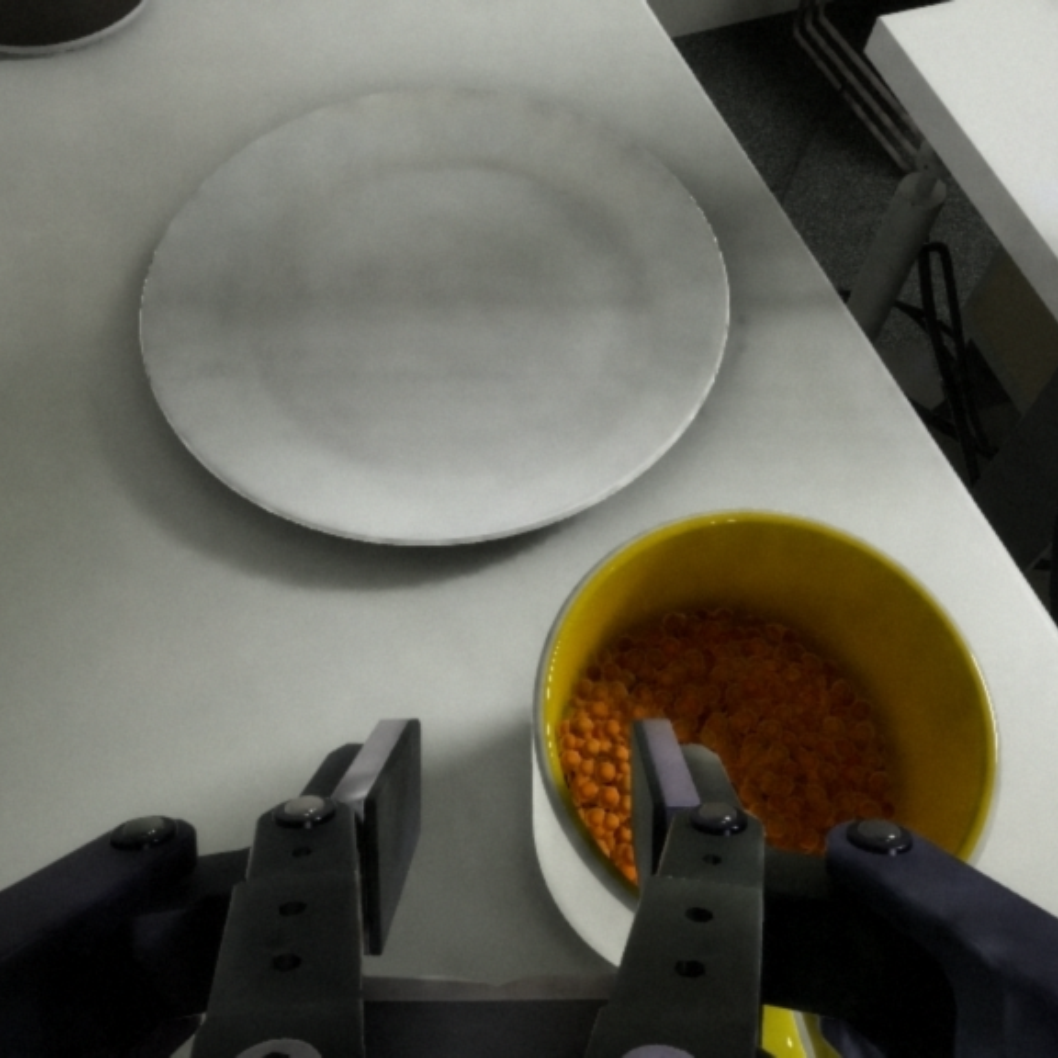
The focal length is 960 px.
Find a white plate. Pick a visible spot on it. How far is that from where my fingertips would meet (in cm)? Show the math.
Where the fingertips would meet: pixel (525, 774), depth: about 16.6 cm
White plate: pixel (537, 254), depth: about 33.8 cm
Forward = object depth - fingertip depth = 33.8 - 16.6 = 17.2 cm
Right of the fingertips: about -0.2 cm
Down from the fingertips: about -13.9 cm
Total distance = sqrt(forward^2 + right^2 + down^2) = sqrt(17.2^2 + (-0.2)^2 + (-13.9)^2) = 22.1 cm
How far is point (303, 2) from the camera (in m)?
0.406
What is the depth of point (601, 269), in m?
0.334
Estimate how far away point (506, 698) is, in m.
0.267
